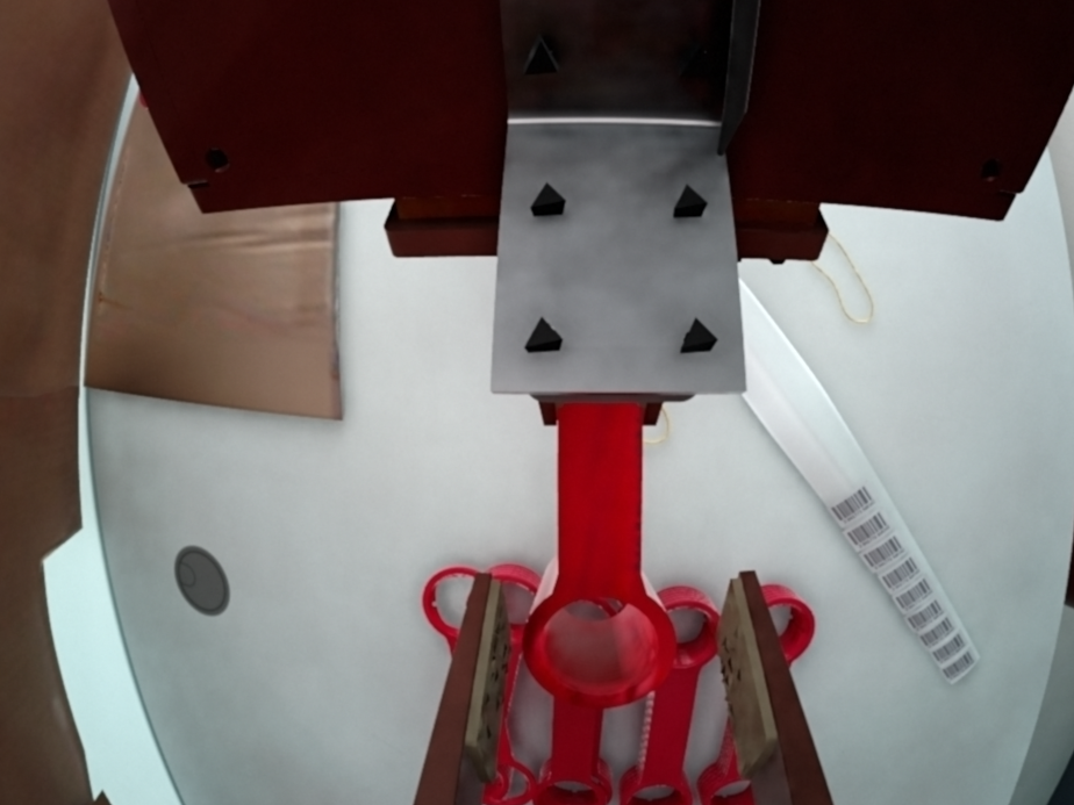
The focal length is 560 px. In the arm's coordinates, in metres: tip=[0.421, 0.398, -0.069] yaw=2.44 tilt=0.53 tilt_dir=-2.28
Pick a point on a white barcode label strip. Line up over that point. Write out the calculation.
White barcode label strip: pixel (773, 375)
Spot straight below the gripper: (611, 577)
Gap right in the picture ≈ 0.082 m
Gap up in the picture ≈ 0.052 m
Picture right, in the arm's axes = (cos(yaw), sin(yaw)) = (cos(2.44), sin(2.44)) = (-0.764, 0.645)
Picture up, in the arm's axes = (-sin(yaw), cos(yaw)) = (-0.645, -0.764)
Move = gap right * picture right + gap up * picture up = 0.082 * (-0.764, 0.645) + 0.052 * (-0.645, -0.764) = (-0.096, 0.013) m
Target = tip + move = (0.421, 0.398) + (-0.096, 0.013) = (0.325, 0.411) m
Distance to move = sqrt((-0.096)^2 + 0.013^2) = 0.097 m
Lined up before moving (within 0.02 m)? 0.097 >= 0.02, so no
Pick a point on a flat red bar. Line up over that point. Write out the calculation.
Flat red bar: pixel (580, 723)
Spot straight below the gripper: (611, 577)
Gap right in the picture ≈ -0.011 m
Gap up in the picture ≈ -0.120 m
Picture right, in the arm's axes = (cos(yaw), sin(yaw)) = (cos(2.44), sin(2.44)) = (-0.764, 0.645)
Picture up, in the arm's axes = (-sin(yaw), cos(yaw)) = (-0.645, -0.764)
Move = gap right * picture right + gap up * picture up = -0.011 * (-0.764, 0.645) + (-0.120) * (-0.645, -0.764) = (0.086, 0.085) m
Target = tip + move = (0.421, 0.398) + (0.086, 0.085) = (0.507, 0.483) m
Distance to move = sqrt(0.086^2 + 0.085^2) = 0.121 m
Lined up before moving (within 0.02 m)? 0.121 >= 0.02, so no
